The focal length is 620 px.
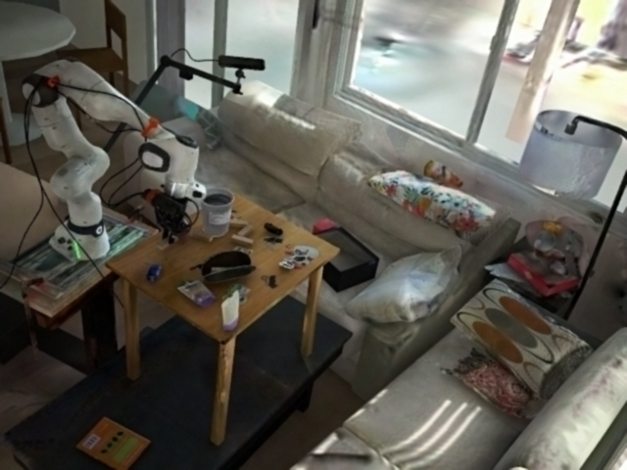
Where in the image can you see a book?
(114,439)

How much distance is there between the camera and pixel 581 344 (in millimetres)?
2410

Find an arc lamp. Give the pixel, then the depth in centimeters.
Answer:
(549,164), 252.4 centimeters

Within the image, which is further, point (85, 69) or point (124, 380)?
point (124, 380)

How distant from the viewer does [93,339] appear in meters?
2.48

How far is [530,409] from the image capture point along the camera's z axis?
232.1 cm

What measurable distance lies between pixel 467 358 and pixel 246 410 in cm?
94.8

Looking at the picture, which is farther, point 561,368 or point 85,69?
point 561,368

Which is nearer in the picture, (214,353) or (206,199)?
(206,199)

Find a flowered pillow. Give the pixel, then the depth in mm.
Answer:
(452, 215), 2899 mm

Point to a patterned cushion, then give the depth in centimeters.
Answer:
[517, 320], 249.5 centimeters

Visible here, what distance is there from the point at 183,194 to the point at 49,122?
50.6 centimetres

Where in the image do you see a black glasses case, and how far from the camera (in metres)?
[238,267], 1.919 metres

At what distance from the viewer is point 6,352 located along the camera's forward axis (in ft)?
8.49

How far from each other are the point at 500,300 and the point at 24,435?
1.86 metres

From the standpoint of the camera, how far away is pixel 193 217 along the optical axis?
7.255ft

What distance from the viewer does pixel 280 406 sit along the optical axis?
2.27 meters

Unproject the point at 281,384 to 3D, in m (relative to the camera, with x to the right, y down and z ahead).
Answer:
(-0.120, 0.565, 2.336)

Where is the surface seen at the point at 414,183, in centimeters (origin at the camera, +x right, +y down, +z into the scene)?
(50.6, -25.7, 308.2)

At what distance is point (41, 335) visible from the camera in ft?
9.07

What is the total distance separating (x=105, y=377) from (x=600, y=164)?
6.832ft

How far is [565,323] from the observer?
2.60 meters
